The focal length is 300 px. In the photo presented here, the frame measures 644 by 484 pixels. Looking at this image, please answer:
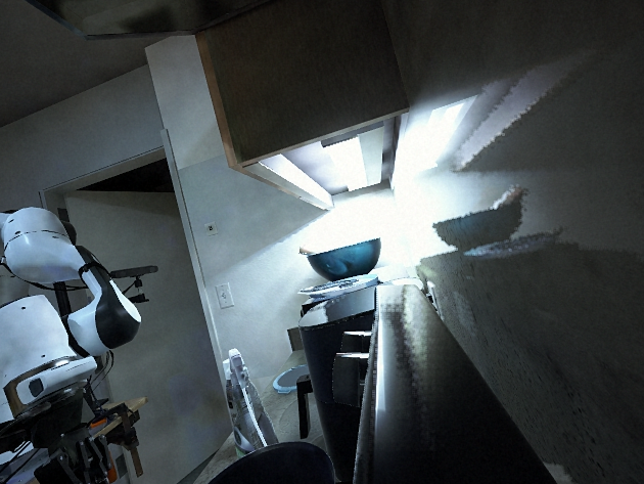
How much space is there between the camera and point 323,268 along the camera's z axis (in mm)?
1038

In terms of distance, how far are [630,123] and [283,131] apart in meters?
0.43

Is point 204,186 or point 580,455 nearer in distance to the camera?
point 580,455

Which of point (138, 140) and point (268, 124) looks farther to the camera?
point (138, 140)

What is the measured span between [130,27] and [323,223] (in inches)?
37.76

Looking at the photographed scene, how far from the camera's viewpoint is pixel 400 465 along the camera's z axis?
0.10m

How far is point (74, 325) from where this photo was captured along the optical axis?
1.763ft

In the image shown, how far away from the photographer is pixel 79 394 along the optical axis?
0.46 meters

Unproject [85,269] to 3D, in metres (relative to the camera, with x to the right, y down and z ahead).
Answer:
(-0.485, 0.056, 0.611)

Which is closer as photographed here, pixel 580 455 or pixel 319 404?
pixel 580 455

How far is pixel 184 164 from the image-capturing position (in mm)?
1471

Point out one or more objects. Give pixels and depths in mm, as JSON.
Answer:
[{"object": "cabinet", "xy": [231, 160], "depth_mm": 491}, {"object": "large blue bowl", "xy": [330, 264], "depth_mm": 1014}, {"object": "clear lunch box lid", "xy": [341, 286], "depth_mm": 834}]

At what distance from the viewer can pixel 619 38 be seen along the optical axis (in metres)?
0.09

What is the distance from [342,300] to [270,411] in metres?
0.45

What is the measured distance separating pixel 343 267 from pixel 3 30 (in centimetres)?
171.0

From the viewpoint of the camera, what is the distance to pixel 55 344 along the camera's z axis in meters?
0.47

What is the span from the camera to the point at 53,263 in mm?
616

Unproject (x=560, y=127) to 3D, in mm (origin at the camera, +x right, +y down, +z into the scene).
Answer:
(103, -49, 127)
